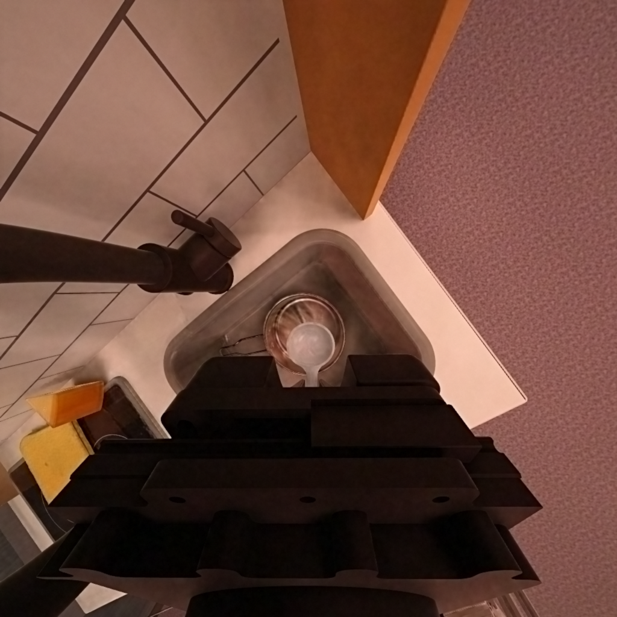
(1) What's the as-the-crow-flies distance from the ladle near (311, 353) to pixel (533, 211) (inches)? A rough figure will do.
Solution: Best guess: 41 inches.
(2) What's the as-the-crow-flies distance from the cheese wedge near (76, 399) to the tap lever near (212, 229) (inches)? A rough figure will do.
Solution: Best guess: 10 inches.
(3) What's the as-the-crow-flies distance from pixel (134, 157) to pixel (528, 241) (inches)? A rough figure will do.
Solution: Best guess: 43 inches.
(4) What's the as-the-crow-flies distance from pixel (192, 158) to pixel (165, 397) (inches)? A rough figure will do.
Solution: Best guess: 9 inches.
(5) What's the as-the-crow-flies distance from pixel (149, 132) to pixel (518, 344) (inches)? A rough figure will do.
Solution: Best guess: 44 inches.
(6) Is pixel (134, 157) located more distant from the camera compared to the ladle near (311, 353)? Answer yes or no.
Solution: no
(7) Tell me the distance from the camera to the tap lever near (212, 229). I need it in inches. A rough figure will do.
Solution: Its depth is about 5 inches.
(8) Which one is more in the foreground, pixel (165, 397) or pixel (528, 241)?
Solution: That's pixel (165, 397).
